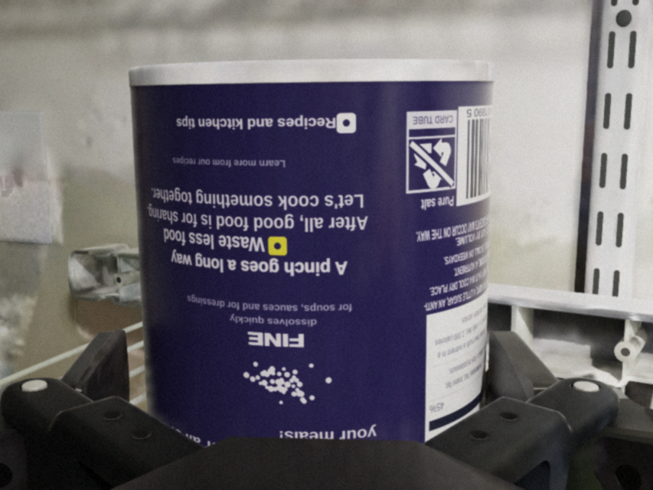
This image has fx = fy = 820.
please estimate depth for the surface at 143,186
0.178 metres

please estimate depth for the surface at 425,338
0.169 metres

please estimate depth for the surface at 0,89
0.629 metres

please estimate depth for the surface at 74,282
0.558 metres

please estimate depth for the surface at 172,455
0.112 metres

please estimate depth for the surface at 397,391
0.168 metres

